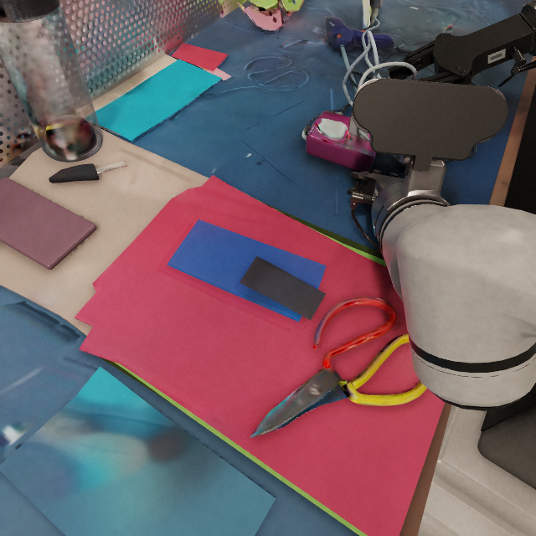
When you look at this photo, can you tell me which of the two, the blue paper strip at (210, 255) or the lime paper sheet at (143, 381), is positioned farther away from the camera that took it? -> the blue paper strip
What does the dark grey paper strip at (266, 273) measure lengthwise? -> 8.7 cm
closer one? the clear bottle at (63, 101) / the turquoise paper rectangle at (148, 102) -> the clear bottle
